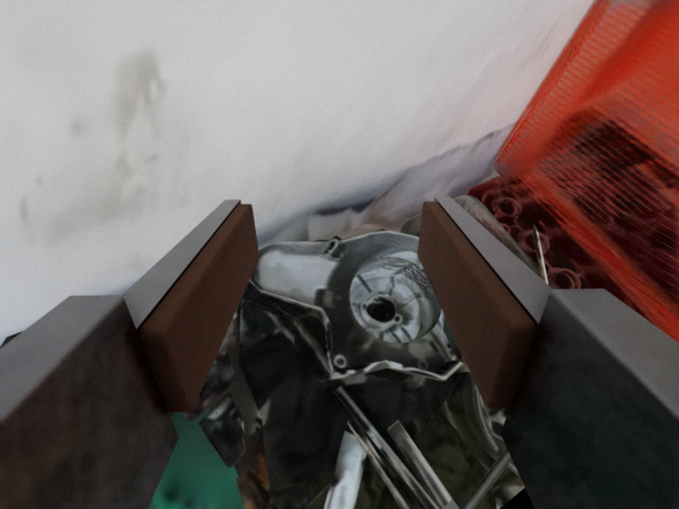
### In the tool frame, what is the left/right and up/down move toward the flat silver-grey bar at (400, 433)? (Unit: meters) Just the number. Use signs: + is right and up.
0.058, -0.259

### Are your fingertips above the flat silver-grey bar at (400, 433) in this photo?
yes

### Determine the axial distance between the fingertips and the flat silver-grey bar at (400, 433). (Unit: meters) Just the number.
0.115

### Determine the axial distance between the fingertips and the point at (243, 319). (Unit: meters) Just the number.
0.203

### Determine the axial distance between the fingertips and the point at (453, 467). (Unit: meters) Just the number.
0.097

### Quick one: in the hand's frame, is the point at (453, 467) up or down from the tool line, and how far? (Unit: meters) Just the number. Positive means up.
-0.281

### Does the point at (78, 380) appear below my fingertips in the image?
yes

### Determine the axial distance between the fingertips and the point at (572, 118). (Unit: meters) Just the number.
0.337

